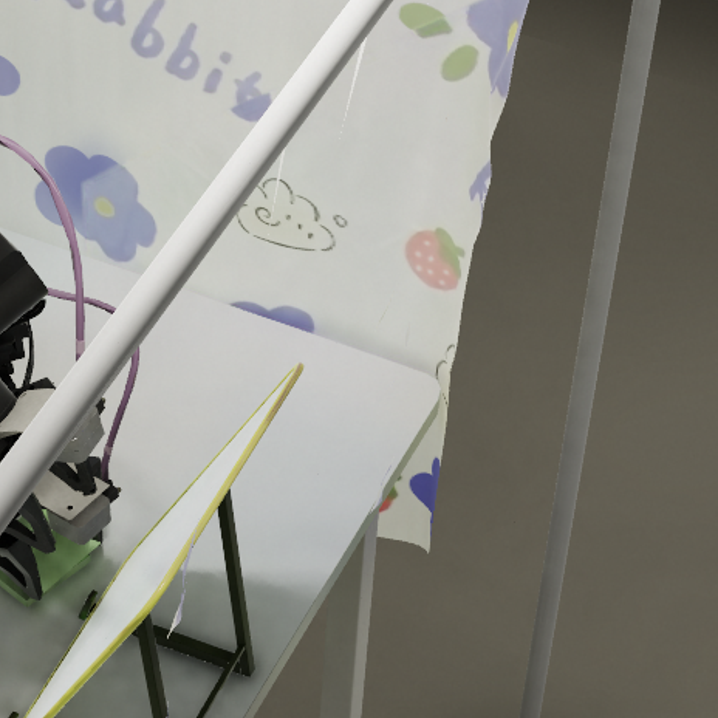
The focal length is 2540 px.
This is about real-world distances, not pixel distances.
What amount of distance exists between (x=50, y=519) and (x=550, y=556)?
2.376ft

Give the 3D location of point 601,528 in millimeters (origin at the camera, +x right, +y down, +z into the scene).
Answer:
(317, 222, 3320)

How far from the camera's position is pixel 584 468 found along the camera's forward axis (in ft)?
11.146

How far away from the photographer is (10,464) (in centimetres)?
116.9

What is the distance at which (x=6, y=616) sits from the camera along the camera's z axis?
2.205m

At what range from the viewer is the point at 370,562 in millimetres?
2566

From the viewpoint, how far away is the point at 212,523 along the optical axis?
229.6 centimetres

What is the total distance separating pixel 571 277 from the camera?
144.45 inches

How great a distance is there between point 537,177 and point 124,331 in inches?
103.57

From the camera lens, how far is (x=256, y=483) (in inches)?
91.92

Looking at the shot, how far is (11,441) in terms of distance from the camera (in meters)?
1.935

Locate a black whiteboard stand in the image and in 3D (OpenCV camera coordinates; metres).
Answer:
(197, 647), at (-0.139, 0.248, 2.174)

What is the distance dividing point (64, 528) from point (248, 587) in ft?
0.650

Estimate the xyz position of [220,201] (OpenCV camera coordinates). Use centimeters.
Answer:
(-7.1, -8.1, 131.0)

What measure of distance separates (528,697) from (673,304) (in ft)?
3.112

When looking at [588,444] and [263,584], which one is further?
[588,444]
